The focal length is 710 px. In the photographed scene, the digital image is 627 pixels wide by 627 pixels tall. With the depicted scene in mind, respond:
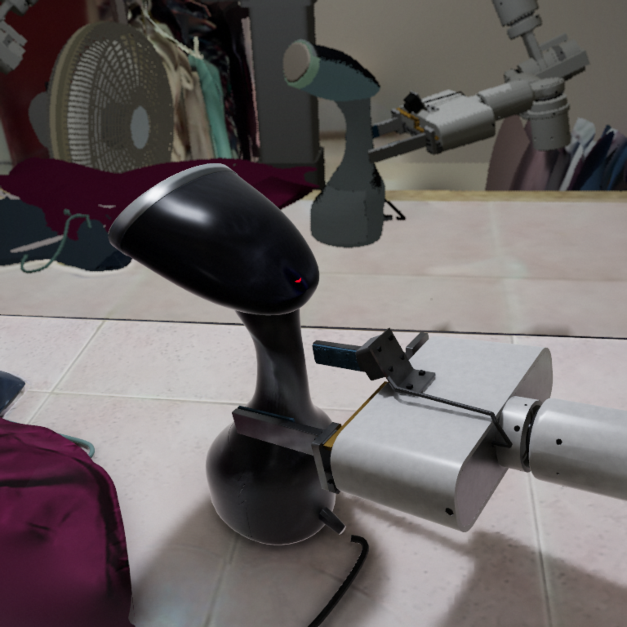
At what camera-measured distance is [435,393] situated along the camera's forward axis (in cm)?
47.2

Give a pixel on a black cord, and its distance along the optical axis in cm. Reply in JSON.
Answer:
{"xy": [344, 584], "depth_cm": 55.9}

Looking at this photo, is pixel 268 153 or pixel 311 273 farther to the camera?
pixel 268 153

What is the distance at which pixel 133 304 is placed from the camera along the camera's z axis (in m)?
0.935

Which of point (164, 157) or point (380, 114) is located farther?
point (164, 157)

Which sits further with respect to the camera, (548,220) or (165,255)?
(548,220)

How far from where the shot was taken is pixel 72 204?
2.865ft

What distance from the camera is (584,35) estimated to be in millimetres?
692

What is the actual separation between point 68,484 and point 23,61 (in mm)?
469

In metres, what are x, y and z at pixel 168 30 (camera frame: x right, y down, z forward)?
(-0.153, -0.298, 0.751)

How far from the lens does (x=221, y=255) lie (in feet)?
1.594

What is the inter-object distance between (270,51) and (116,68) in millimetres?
175

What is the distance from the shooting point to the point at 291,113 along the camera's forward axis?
2.543ft

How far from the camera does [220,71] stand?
2.506 ft

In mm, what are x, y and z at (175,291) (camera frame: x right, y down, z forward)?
(-178, -29, 914)

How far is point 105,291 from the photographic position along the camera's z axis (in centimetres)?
93.0

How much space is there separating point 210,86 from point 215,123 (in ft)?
0.131

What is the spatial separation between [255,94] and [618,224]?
0.420m
